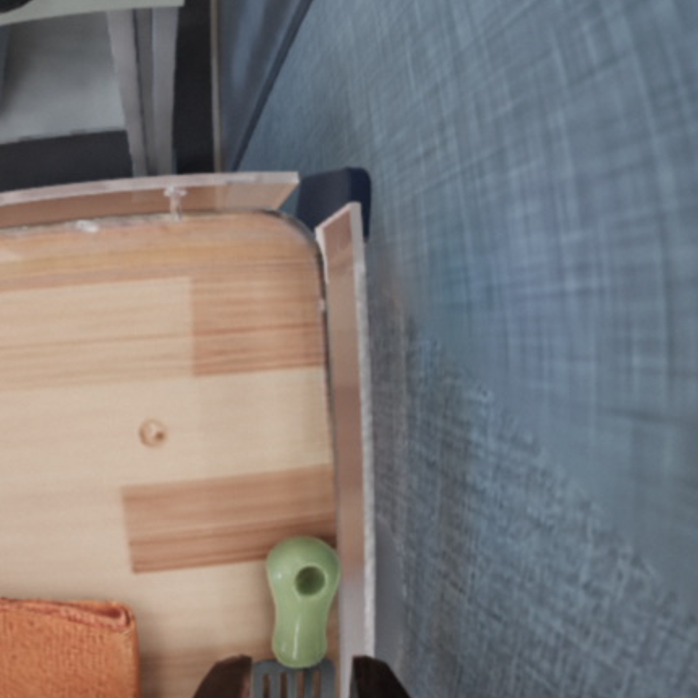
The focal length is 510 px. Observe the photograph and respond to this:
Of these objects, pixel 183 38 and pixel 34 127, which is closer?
pixel 34 127

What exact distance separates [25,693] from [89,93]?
1.656 ft

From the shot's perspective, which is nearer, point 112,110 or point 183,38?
point 112,110

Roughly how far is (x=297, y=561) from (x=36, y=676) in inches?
3.85

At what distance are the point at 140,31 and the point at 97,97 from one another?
0.732ft

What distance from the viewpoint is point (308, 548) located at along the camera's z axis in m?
0.14

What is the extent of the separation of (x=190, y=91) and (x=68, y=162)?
0.20m

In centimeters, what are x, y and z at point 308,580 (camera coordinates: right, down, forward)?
(-1.1, 7.2, 14.9)

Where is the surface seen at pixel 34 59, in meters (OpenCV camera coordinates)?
(-0.312, -0.305, 0.400)

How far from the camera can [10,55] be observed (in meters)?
0.39

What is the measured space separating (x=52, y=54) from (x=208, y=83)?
26.8 cm

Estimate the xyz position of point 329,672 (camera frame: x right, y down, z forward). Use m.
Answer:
(-0.004, 0.116, 0.160)

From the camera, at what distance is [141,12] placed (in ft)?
0.76

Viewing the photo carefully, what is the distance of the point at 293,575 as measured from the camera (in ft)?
0.46

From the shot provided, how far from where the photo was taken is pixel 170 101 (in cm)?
33.2

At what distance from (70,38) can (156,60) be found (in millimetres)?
262

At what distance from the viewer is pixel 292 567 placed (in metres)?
0.14

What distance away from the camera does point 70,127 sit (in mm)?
418

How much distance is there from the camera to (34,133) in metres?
0.41

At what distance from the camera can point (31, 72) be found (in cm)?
40.0
